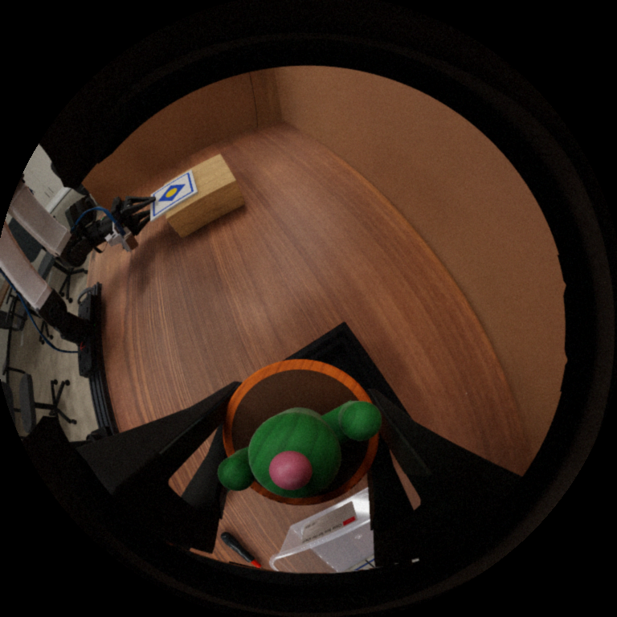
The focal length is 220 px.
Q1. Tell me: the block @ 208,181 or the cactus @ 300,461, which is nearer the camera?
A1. cactus

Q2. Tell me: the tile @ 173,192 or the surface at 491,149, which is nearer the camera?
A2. surface at 491,149

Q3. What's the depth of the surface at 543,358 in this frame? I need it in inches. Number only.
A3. 7.2

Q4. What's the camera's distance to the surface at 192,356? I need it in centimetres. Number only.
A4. 32.6

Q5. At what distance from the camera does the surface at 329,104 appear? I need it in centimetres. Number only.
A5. 36.2

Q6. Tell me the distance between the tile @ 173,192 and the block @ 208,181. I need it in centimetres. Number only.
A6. 8.9

